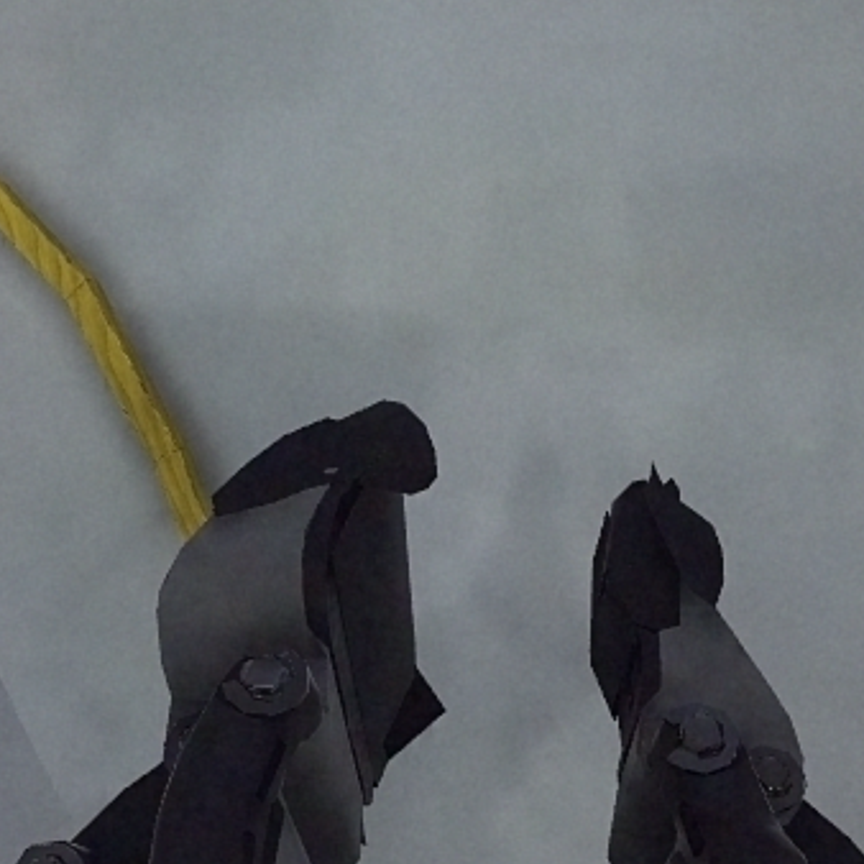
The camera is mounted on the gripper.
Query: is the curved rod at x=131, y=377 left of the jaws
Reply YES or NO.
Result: YES
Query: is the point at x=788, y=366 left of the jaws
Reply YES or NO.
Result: NO
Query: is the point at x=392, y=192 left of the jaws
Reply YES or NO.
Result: YES
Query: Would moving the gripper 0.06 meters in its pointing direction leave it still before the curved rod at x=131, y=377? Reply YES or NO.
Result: NO
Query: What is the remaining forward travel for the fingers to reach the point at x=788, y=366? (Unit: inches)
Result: 2.7 inches
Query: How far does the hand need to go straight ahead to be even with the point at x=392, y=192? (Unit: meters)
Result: 0.076 meters
